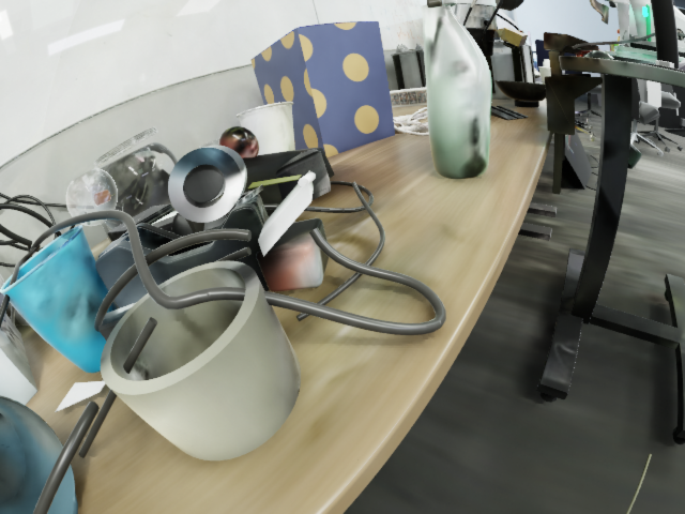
measured depth of the bottle at <461, 88> = 25 cm
measured depth of the point at <444, 283> = 18 cm
measured depth of the point at <76, 359> = 15 cm
measured depth of the point at <416, 409> = 13 cm
measured depth of the point at <13, 297> = 11 cm
measured depth of the point at <458, 412> = 66 cm
Euclidean distance the point at <444, 283> to the bottle at <461, 88> = 20 cm
nearer the camera, the point at <553, 313> or the point at <269, 136> = the point at <269, 136>
